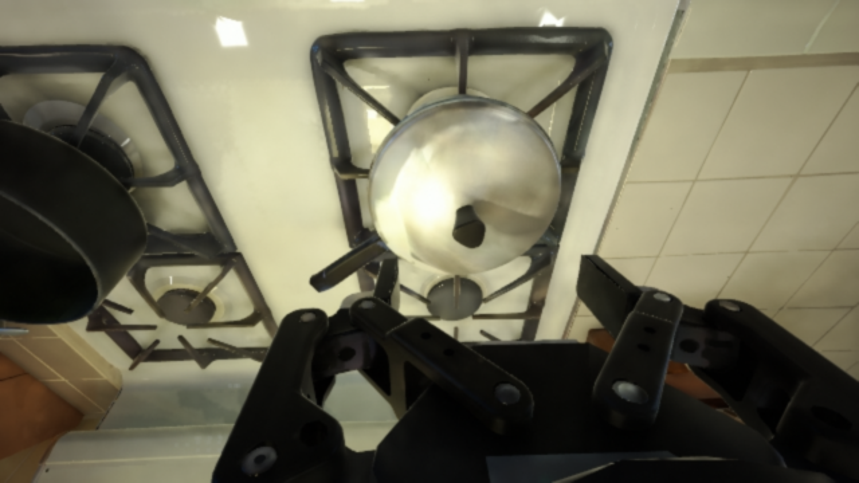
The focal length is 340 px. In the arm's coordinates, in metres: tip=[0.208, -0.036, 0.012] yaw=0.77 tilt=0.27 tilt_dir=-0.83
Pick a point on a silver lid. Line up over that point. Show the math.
Silver lid: pixel (487, 199)
Going straight down, the gripper lands at: (464, 176)
Error right in the picture ~ 0.020 m
Error up in the picture ~ -0.019 m
Picture right, in the arm's axes = (cos(yaw), sin(yaw)) = (cos(0.77), sin(0.77)) = (0.718, 0.696)
Picture up, in the arm's axes = (-sin(yaw), cos(yaw)) = (-0.696, 0.718)
Move = error right * picture right + error up * picture up = 0.020 * (0.718, 0.696) + (-0.019) * (-0.696, 0.718) = (0.028, 0.000) m
New position = tip + move = (0.208, -0.036) + (0.028, 0.000) = (0.236, -0.036) m
Length of the move = sqrt(0.028**2 + 0.000**2) = 0.028 m
Lined up before moving (within 0.02 m)? 0.028 >= 0.02, so no
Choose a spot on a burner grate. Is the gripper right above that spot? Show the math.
Burner grate: pixel (101, 59)
Going straight down, the gripper lands at: (464, 176)
Error right in the picture ~ -0.302 m
Error up in the picture ~ 0.067 m
Picture right, in the arm's axes = (cos(yaw), sin(yaw)) = (cos(0.77), sin(0.77)) = (0.718, 0.696)
Picture up, in the arm's axes = (-sin(yaw), cos(yaw)) = (-0.696, 0.718)
Move = error right * picture right + error up * picture up = -0.302 * (0.718, 0.696) + 0.067 * (-0.696, 0.718) = (-0.263, -0.162) m
New position = tip + move = (0.208, -0.036) + (-0.263, -0.162) = (-0.055, -0.198) m
Length of the move = sqrt((-0.263)**2 + (-0.162)**2) = 0.309 m
Lined up (within 0.02 m)? 0.309 >= 0.02, so no
